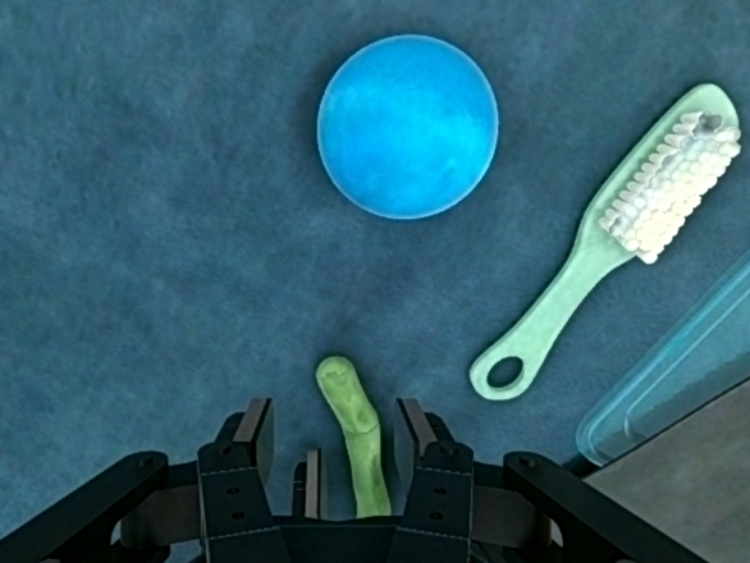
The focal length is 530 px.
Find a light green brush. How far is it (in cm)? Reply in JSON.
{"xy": [696, 141], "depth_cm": 20.2}
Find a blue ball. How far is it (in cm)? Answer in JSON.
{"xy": [406, 115], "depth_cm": 15.7}
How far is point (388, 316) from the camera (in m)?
0.248
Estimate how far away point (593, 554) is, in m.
0.102
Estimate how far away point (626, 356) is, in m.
0.256
